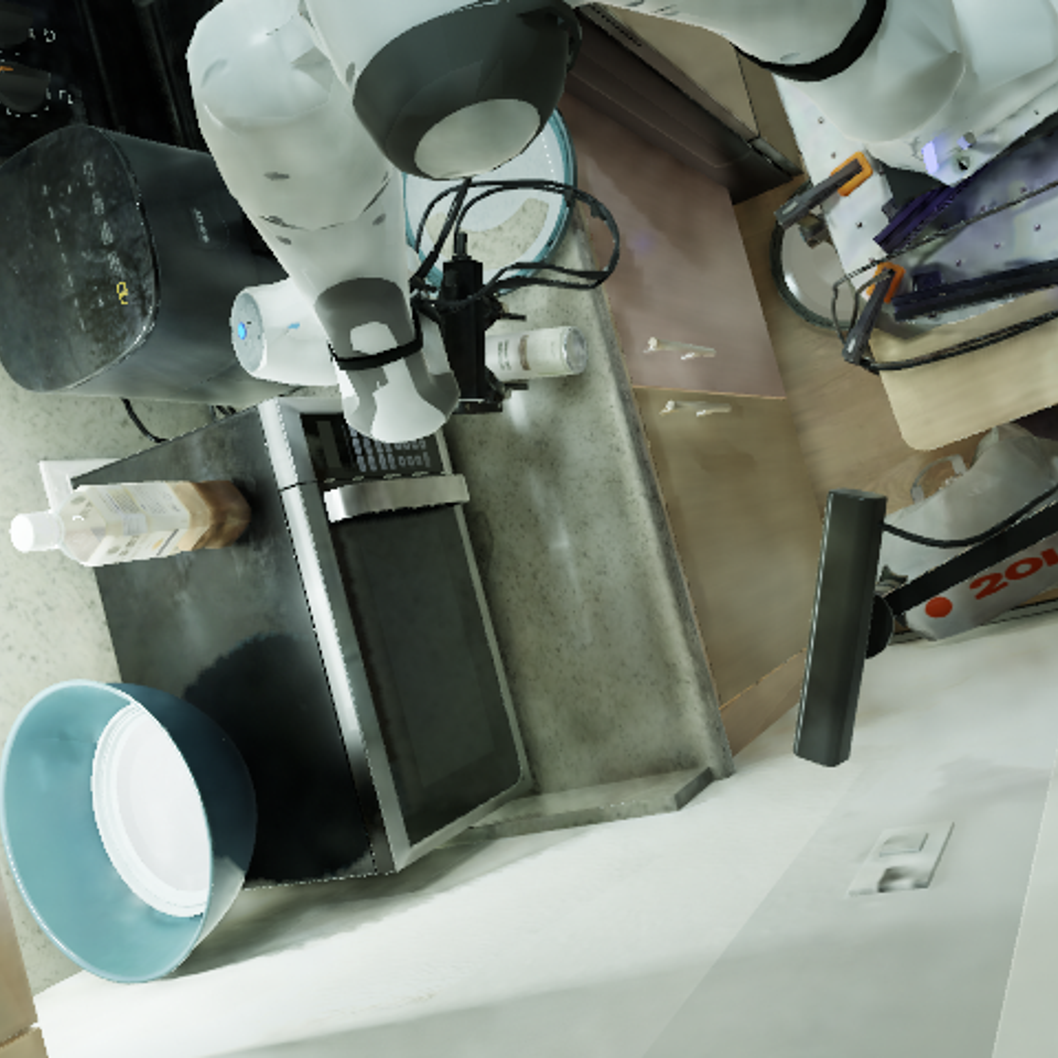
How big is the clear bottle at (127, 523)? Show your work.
Physical size ≈ 18.3 cm
Edge pixels: (59, 527), (251, 517)
Size in pixels = √((251 - 59)² + (527 - 517)²) = 192 px
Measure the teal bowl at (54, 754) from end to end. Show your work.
Physical size ≈ 29.8 cm
Edge pixels: (110, 980), (138, 685)
Size in pixels = √((138 - 110)² + (980 - 685)²) = 296 px
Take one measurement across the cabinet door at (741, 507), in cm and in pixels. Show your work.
Physical size ≈ 40.6 cm
Edge pixels: (710, 394), (784, 661)
Size in pixels = √((784 - 710)² + (661 - 394)²) = 277 px
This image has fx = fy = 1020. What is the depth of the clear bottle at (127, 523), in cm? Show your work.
Distance from the camera = focal length · physical size / size in pixels = 1020 · 18.3 / 192 = 97.2 cm
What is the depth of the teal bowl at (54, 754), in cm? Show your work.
Distance from the camera = focal length · physical size / size in pixels = 1020 · 29.8 / 296 = 102.7 cm
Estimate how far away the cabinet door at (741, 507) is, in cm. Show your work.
Distance from the camera = focal length · physical size / size in pixels = 1020 · 40.6 / 277 = 149.5 cm
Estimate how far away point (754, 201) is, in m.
1.950
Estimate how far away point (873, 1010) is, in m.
0.536
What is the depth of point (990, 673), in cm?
132.8
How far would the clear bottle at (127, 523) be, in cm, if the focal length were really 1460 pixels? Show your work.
Distance from the camera = focal length · physical size / size in pixels = 1460 · 18.3 / 192 = 139.2 cm
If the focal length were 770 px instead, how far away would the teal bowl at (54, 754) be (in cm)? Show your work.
Distance from the camera = focal length · physical size / size in pixels = 770 · 29.8 / 296 = 77.5 cm
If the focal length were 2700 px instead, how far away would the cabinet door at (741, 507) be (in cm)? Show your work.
Distance from the camera = focal length · physical size / size in pixels = 2700 · 40.6 / 277 = 395.7 cm
